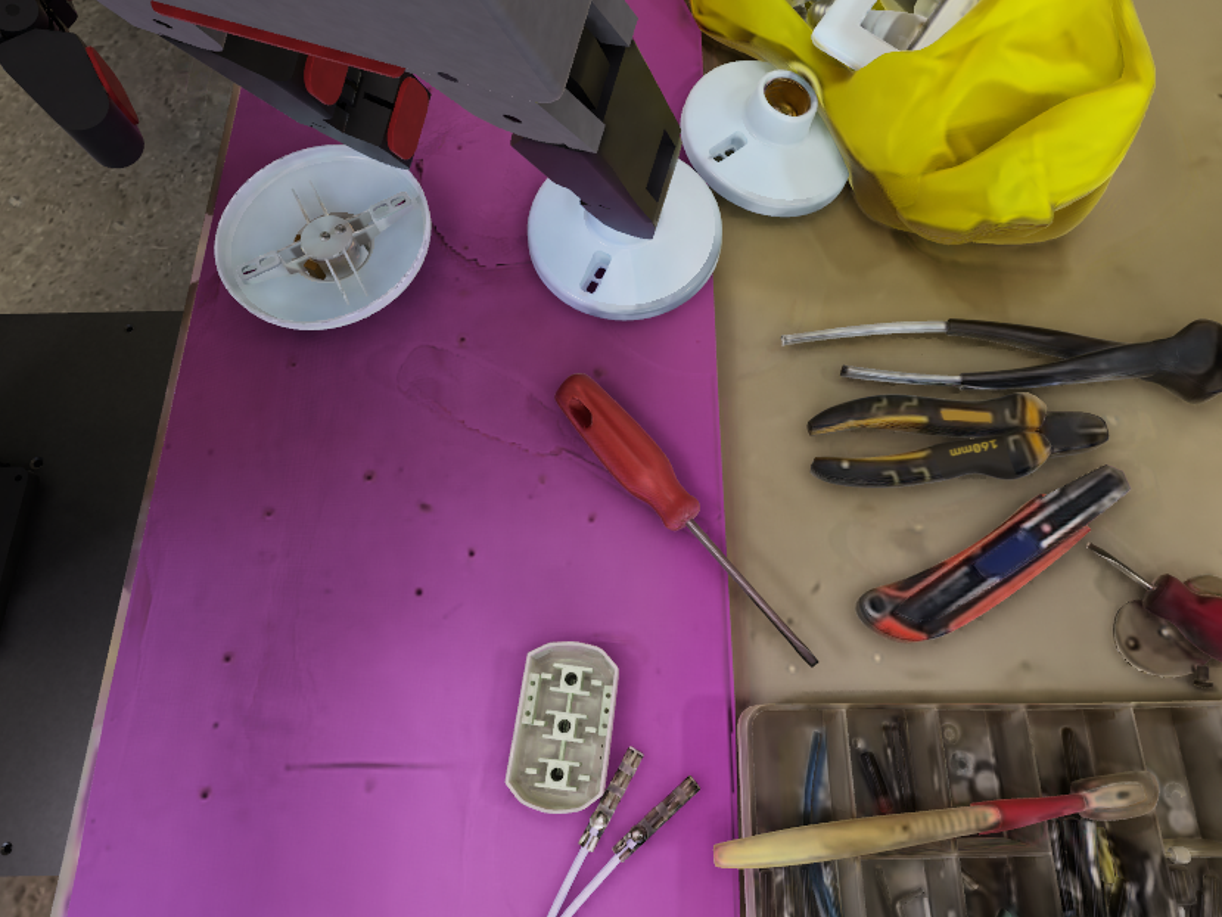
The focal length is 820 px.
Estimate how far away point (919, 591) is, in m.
0.408
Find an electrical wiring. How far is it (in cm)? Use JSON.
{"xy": [652, 826], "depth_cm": 36.2}
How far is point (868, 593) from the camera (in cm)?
41.0
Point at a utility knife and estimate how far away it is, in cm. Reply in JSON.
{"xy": [1010, 562], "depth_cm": 41.1}
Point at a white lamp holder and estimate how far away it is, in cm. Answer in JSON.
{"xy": [764, 98], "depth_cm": 47.2}
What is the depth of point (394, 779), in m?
0.375
